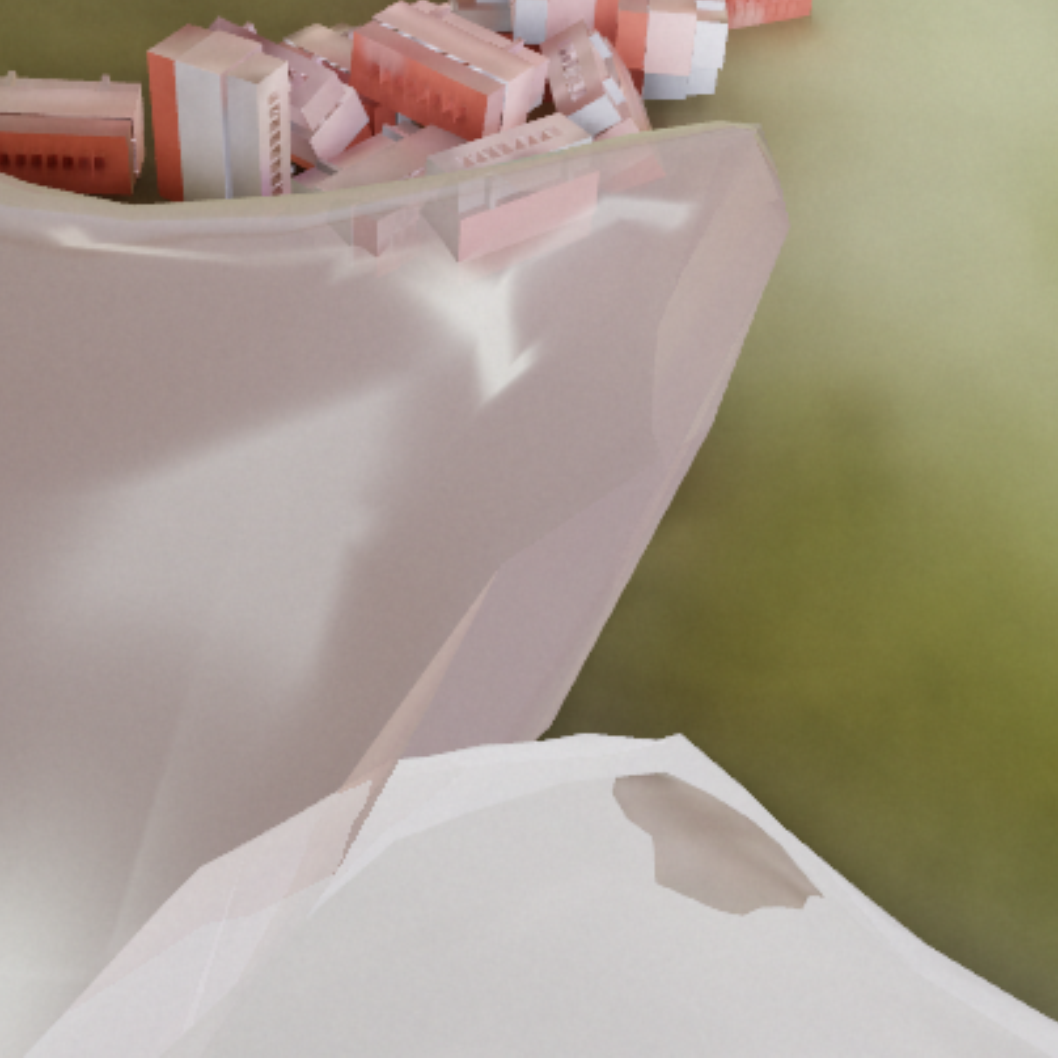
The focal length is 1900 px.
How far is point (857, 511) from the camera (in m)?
0.301
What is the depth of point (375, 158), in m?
0.342
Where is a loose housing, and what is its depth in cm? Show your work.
Position in the image: (483, 95)
Endpoints: (358, 28), (533, 109)
Size in pixels = sqrt((533 - 358)**2 + (109 - 28)**2) = 193 px
Actual size ~ 3.5 cm
Depth = focal length * actual size / size in pixels = 1900 * 3.5 / 193 = 34.5 cm
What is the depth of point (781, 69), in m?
0.410
